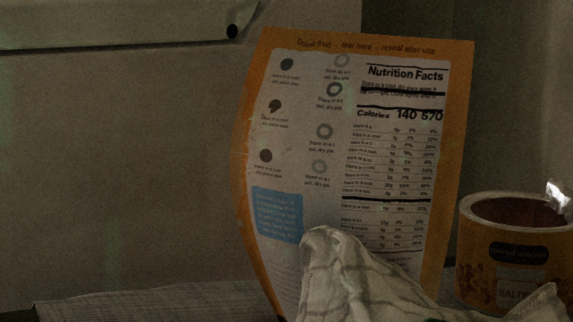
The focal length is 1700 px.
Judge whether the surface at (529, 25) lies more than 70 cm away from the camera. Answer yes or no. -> yes
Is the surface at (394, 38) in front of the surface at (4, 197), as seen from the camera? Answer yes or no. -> yes
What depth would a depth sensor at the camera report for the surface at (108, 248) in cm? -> 122.9 cm
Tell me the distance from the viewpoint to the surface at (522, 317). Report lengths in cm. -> 103.1 cm
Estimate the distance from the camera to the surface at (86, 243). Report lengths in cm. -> 122.1 cm
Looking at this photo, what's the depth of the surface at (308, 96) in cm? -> 101.3 cm
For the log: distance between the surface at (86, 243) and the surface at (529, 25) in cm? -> 38.7 cm
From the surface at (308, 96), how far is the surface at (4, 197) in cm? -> 27.7 cm
